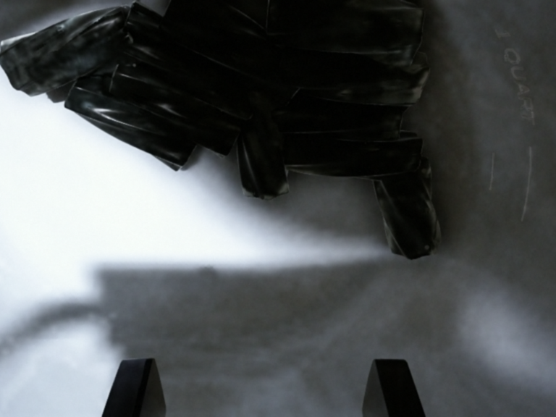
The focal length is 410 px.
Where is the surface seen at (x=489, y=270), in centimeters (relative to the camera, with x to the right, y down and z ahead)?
(7.3, 2.1, 14.5)

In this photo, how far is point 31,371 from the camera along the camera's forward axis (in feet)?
0.562

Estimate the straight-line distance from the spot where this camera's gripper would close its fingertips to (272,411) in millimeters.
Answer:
105

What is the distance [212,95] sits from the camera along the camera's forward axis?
126 millimetres

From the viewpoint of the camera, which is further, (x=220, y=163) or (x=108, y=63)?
(x=220, y=163)

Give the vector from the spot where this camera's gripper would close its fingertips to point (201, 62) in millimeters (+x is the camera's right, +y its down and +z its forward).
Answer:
(-20, -82, 23)

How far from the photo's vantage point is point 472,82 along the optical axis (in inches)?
4.87

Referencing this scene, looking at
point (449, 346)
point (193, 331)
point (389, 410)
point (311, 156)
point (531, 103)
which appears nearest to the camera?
point (389, 410)

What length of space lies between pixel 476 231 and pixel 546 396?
5.4cm

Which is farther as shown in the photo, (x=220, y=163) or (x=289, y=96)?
(x=220, y=163)

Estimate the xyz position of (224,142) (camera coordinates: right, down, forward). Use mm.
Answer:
(-17, -22, 134)

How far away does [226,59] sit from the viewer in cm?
11.8

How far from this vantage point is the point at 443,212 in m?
0.160

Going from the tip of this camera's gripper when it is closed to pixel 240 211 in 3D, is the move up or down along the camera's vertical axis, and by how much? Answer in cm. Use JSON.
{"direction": "up", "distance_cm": 3.8}

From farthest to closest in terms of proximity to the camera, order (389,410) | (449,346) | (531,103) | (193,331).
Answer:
(193,331) → (449,346) → (531,103) → (389,410)

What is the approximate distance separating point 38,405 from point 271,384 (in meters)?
0.101

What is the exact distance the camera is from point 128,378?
83 mm

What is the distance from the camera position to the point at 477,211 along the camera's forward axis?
147 millimetres

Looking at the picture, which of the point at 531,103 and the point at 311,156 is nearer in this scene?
the point at 531,103

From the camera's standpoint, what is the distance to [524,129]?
116 millimetres

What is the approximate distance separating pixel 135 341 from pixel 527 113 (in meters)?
0.184

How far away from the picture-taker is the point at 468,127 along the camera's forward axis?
0.136 meters

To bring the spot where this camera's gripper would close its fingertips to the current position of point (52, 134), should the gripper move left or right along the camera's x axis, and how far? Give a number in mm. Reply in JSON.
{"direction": "left", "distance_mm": 78}

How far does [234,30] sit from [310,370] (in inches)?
5.98

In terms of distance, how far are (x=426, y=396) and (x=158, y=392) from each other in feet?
0.368

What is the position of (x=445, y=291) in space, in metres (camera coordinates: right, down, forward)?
(0.065, 0.032, 0.163)

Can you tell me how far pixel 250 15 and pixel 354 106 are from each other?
43mm
